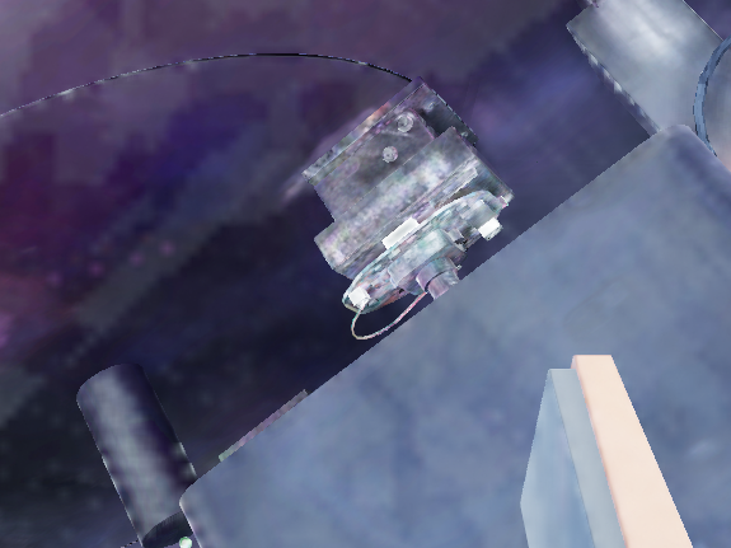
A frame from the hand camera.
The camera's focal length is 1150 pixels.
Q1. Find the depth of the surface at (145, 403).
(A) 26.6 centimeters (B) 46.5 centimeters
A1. B

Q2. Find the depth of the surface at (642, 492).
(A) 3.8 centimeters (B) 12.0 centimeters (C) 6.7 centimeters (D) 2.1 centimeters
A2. B

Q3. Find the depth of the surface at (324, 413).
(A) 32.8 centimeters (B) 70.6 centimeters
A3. A

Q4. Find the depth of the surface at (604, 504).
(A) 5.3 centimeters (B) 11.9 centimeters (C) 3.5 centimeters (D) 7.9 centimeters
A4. B

